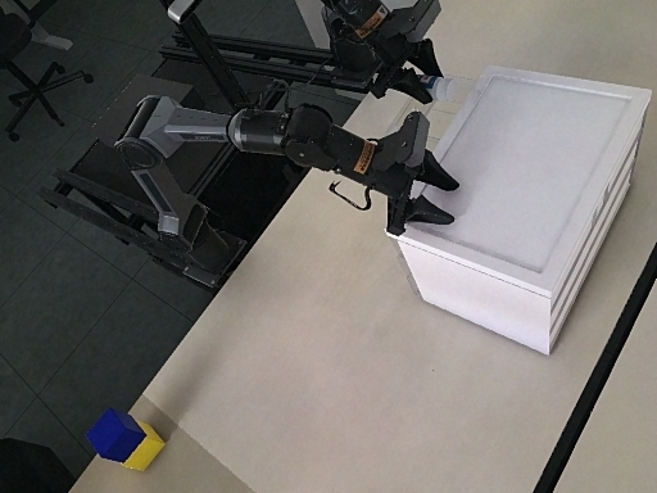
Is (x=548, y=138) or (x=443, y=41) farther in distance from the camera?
(x=443, y=41)

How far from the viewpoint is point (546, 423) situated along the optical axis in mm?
770

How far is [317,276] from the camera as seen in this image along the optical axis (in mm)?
1042

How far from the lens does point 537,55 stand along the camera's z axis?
3.740 ft

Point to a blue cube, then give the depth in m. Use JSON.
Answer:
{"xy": [107, 433], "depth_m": 0.880}

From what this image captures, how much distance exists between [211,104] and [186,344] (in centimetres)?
73.1

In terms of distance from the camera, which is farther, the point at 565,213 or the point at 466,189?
the point at 466,189

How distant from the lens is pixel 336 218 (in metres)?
1.10

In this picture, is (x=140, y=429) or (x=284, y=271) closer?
(x=140, y=429)

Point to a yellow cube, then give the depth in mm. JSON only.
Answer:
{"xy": [139, 456], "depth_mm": 928}

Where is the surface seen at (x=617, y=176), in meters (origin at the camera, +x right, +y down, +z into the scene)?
(0.430, -0.104, 0.762)

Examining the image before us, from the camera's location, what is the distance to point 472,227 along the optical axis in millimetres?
713

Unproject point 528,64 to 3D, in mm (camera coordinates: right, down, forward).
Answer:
(442, -402, 1136)

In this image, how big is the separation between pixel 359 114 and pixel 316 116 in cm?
60.2

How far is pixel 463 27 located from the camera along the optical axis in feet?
4.15

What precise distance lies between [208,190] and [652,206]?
97.8 centimetres

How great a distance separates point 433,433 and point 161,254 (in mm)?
730

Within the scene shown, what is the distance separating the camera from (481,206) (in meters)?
0.73

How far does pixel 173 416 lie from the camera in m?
0.99
